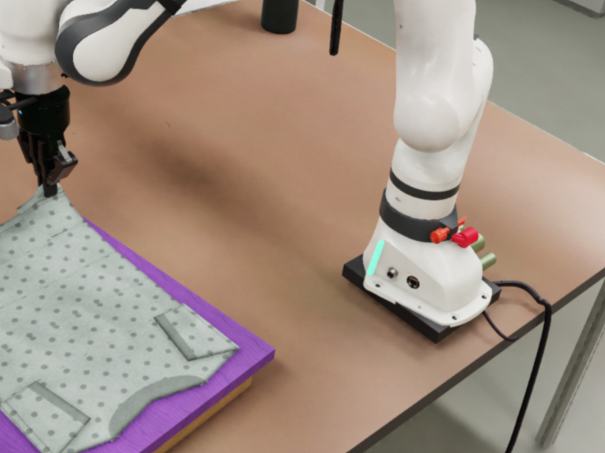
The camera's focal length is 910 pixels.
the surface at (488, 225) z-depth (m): 1.7
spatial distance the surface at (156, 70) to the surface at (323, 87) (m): 0.4
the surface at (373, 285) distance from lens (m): 1.5
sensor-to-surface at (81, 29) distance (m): 1.2
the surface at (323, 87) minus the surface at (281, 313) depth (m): 0.6
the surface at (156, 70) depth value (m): 2.0
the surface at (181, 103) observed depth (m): 1.9
